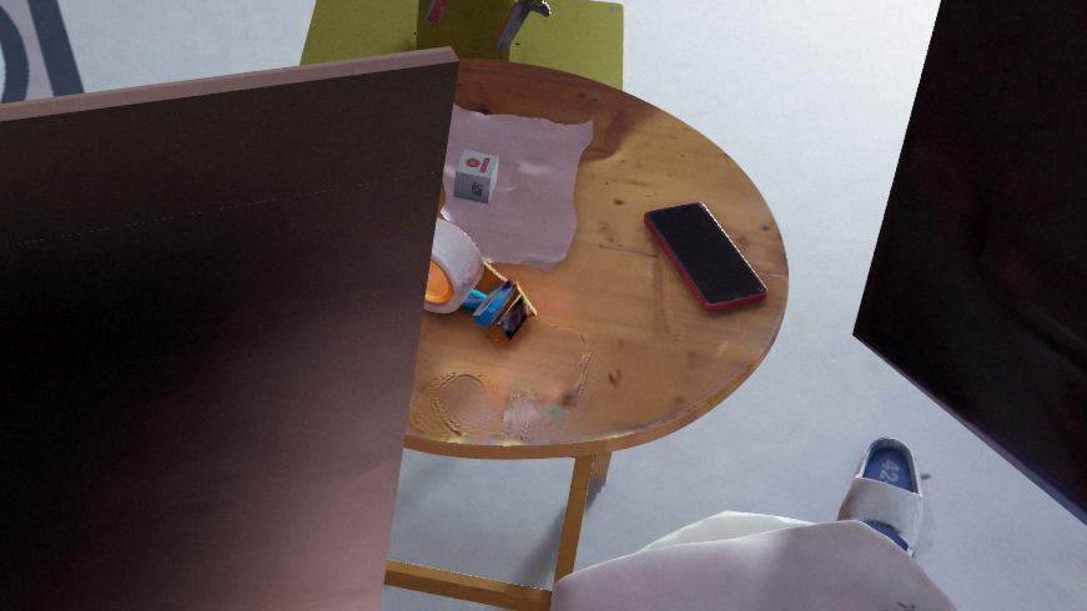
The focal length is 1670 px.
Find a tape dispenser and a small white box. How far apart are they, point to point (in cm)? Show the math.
Tape dispenser: pixel (493, 292), depth ≈ 175.8 cm
Small white box: pixel (483, 172), depth ≈ 190.4 cm
Offset in the image plane ≈ 13.3 cm
Depth offset = 190.4 - 175.8 = 14.6 cm
Total distance = √(offset in the image plane² + depth offset²) = √(13.3² + 14.6²) = 19.7 cm
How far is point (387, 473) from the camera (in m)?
0.98
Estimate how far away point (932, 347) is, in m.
2.06
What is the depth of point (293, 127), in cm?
74.0
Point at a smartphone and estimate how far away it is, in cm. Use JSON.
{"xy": [690, 246], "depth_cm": 188.2}
